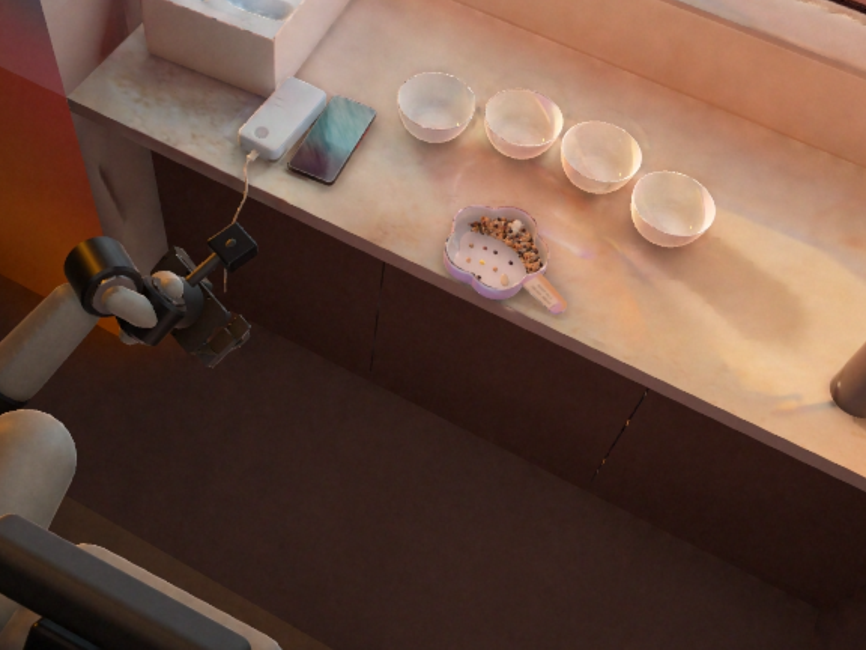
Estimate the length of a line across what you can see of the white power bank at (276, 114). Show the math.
Actual size ~ 7.7 cm
Edge pixels: (263, 103), (300, 135)
Size in pixels = sqrt((300 - 263)**2 + (135 - 103)**2) = 49 px
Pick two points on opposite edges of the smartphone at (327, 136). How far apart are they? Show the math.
Actual size ~ 7.9 cm
Edge pixels: (311, 126), (353, 153)
Size in pixels = sqrt((353 - 311)**2 + (153 - 126)**2) = 50 px
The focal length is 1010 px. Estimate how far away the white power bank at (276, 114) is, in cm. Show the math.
Distance from the camera = focal length * actual size / size in pixels = 1010 * 7.7 / 49 = 158.7 cm
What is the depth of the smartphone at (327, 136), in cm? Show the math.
Distance from the camera = focal length * actual size / size in pixels = 1010 * 7.9 / 50 = 159.6 cm
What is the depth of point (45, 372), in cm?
100.6
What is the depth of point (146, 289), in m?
1.01
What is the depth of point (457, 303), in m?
1.72
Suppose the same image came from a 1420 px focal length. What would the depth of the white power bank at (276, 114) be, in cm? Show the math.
Distance from the camera = focal length * actual size / size in pixels = 1420 * 7.7 / 49 = 223.1 cm
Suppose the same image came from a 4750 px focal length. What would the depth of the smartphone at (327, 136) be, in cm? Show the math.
Distance from the camera = focal length * actual size / size in pixels = 4750 * 7.9 / 50 = 750.5 cm
